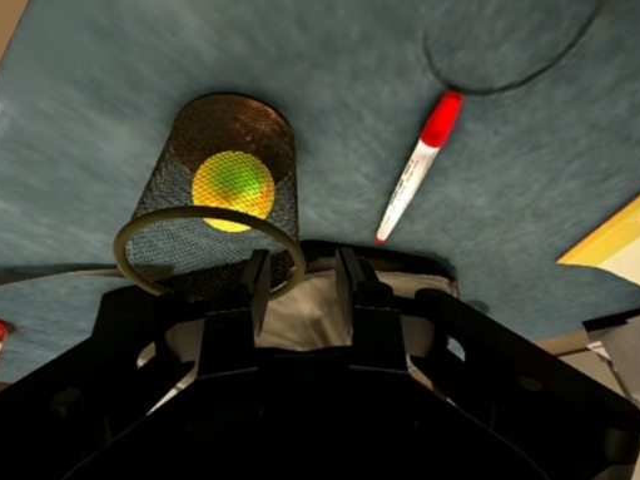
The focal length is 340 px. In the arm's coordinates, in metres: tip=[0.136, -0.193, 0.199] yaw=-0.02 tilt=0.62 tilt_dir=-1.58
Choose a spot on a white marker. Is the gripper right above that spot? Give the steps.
White marker: at (406, 183)
Where the gripper would land: (301, 133)
Gap right in the image ≈ 0.074 m
Gap up in the image ≈ -0.034 m
Image right, in the arm's axes = (cos(yaw), sin(yaw)) = (cos(-0.02), sin(-0.02)) = (1.000, -0.020)
Image up, in the arm's axes = (-sin(yaw), cos(yaw)) = (0.020, 1.000)
Move = gap right * image right + gap up * image up = 0.074 * (1.000, -0.020) + (-0.034) * (0.020, 1.000) = (0.073, -0.035) m
New position = tip + move = (0.136, -0.193) + (0.073, -0.035) = (0.209, -0.228) m
Distance to move = sqrt(0.073^2 + (-0.035)^2) = 0.081 m
Lined up (within 0.02 m)? 0.081 >= 0.02, so no
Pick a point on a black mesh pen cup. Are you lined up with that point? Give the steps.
Black mesh pen cup: at (266, 140)
Where the gripper would land: (301, 133)
Gap right in the image ≈ -0.024 m
Gap up in the image ≈ -0.003 m
Image right, in the arm's axes = (cos(yaw), sin(yaw)) = (cos(-0.02), sin(-0.02)) = (1.000, -0.020)
Image up, in the arm's axes = (-sin(yaw), cos(yaw)) = (0.020, 1.000)
Move = gap right * image right + gap up * image up = -0.024 * (1.000, -0.020) + (-0.003) * (0.020, 1.000) = (-0.024, -0.003) m
New position = tip + move = (0.136, -0.193) + (-0.024, -0.003) = (0.112, -0.196) m
Distance to move = sqrt((-0.024)^2 + (-0.003)^2) = 0.024 m
Lined up (within 0.02 m)? 0.024 >= 0.02, so no
